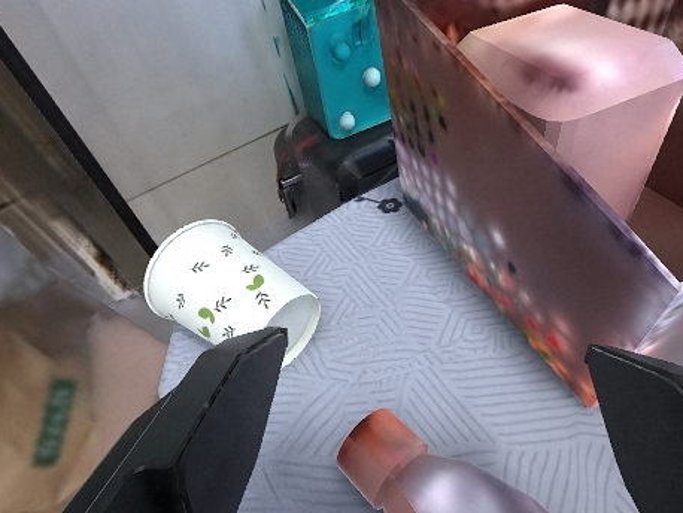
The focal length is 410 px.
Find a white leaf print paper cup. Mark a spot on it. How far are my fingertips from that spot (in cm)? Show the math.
Where the fingertips would meet: pixel (440, 343), depth ≈ 10.8 cm
White leaf print paper cup: pixel (196, 284), depth ≈ 22.3 cm
Ahead = object depth - fingertip depth = 22.3 - 10.8 = 11.5 cm
Right of the fingertips ≈ -11.7 cm
Down from the fingertips ≈ -1.6 cm
Distance = √(ahead² + right² + down²) = √(11.5² + (-11.7)² + (-1.6)²) = 16.5 cm
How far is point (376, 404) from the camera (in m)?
0.229
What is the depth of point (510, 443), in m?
0.208
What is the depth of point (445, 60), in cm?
19.7
